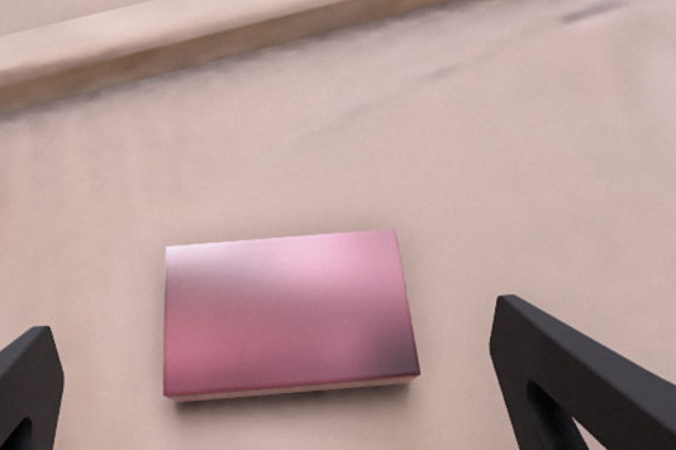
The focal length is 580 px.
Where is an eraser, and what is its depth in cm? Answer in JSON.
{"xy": [280, 307], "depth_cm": 13.7}
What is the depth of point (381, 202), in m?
0.165
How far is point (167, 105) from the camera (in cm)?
18.1
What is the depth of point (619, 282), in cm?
15.3
